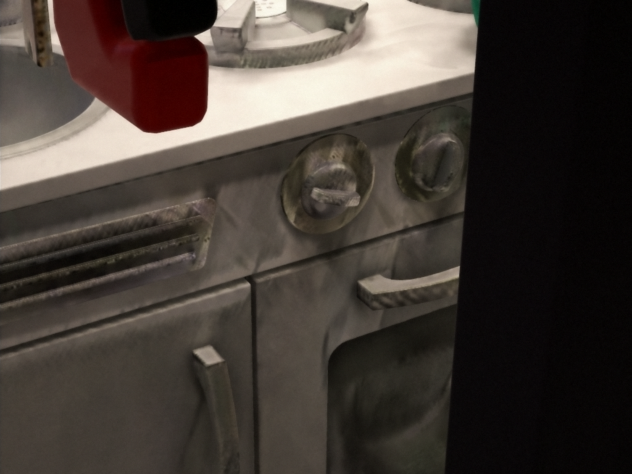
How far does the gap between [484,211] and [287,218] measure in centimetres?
28.0

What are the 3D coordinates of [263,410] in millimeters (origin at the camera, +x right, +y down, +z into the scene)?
(-31, 101, 713)

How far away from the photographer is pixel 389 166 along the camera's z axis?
0.68 metres

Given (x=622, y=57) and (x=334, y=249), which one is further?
(x=334, y=249)

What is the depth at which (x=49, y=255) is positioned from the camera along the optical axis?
0.59 meters

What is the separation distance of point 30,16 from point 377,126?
288mm

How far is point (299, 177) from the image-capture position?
2.128ft

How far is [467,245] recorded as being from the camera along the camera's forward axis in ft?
1.31

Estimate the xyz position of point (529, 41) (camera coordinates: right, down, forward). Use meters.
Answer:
(0.060, -0.055, 0.346)

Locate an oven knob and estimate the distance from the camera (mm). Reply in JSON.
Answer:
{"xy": [340, 184], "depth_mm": 658}

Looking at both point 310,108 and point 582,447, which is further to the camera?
point 310,108

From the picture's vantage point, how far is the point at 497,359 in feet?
1.31

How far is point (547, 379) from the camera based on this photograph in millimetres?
381

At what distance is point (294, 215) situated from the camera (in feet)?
2.16

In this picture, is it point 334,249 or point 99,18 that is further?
point 334,249

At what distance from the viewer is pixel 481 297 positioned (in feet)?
1.31

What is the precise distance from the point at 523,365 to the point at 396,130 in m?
0.30

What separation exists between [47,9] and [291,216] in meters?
0.27
